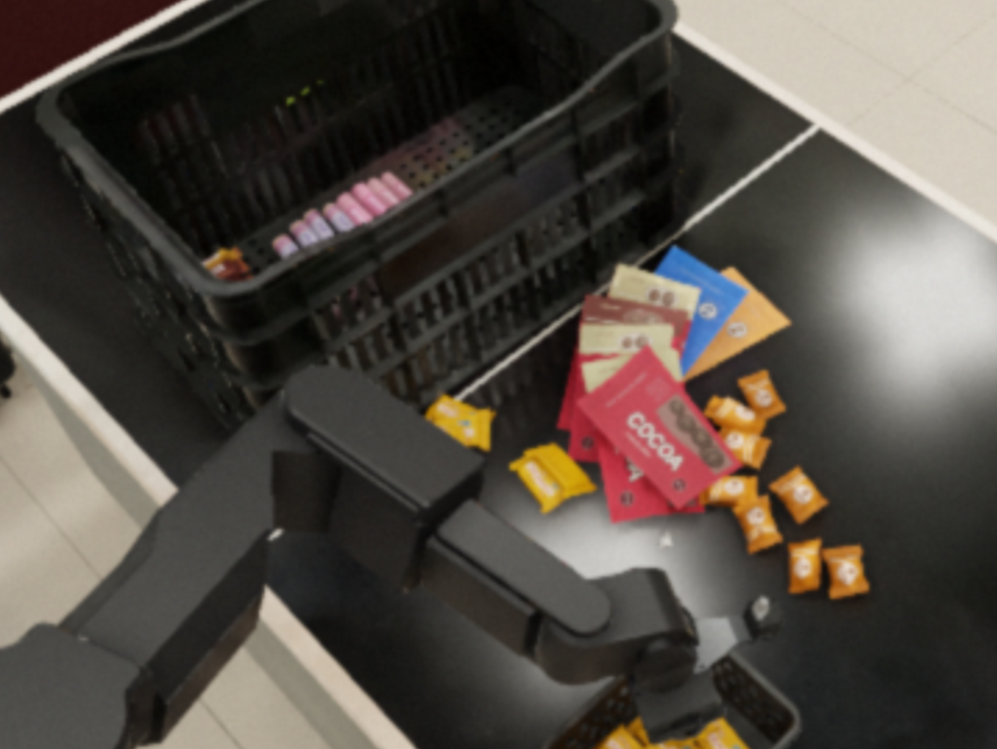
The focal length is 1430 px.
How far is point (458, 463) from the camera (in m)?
1.11
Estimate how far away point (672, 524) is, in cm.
148.0
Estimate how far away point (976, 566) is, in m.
1.44
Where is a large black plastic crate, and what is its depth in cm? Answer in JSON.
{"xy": [235, 335], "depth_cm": 132.6}
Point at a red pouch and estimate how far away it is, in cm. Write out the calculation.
Location: (692, 446)
Edges: (613, 374), (703, 490)
Size in the image = sqrt((703 - 613)^2 + (490 - 374)^2) = 147 px
Physical size: about 15.4 cm
Depth = focal length * physical size / size in the image = 1430 * 15.4 / 147 = 149.8 cm
